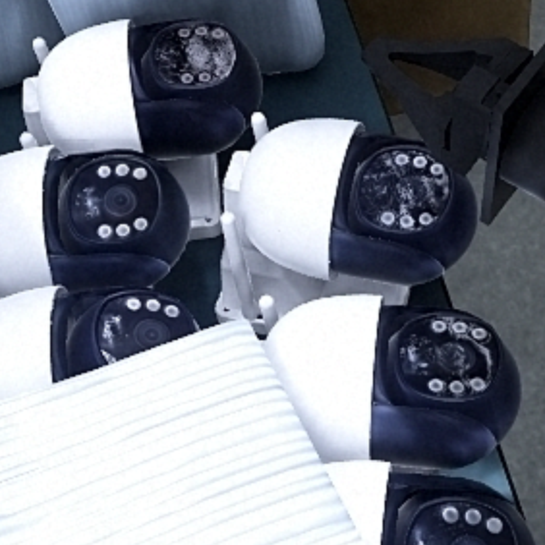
camera to the ribbed packaging bag at column 209, row 520 distance pls
Answer in cm. Digits only. Answer: 71.1
Find the depth of point column 49, row 387. Answer in cm. Digits only. Answer: 77.4
Between the ribbed packaging bag at column 209, row 520 and point column 49, row 387, what's the distance in cm? Digits only. Answer: 13.7
What's the distance to point column 532, row 240 from the camera position in cm? Digits only. Answer: 194.2
Which is further into the scene, point column 18, row 225 or point column 484, row 312? Answer: point column 484, row 312
